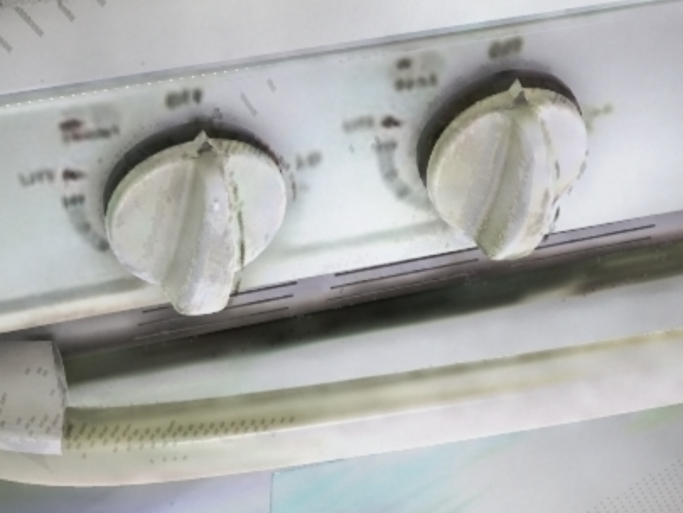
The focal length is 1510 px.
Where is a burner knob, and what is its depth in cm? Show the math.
Location: (513, 117)
Edge pixels: (448, 224), (564, 84)
Span in the image = sqrt((564 - 448)^2 + (224 - 84)^2) = 182 px
Physical span: about 5.3 cm
Depth = focal length * physical span / span in the image = 1510 * 5.3 / 182 = 44.0 cm
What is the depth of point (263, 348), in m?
0.501
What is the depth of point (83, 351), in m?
0.471
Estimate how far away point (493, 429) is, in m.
0.482
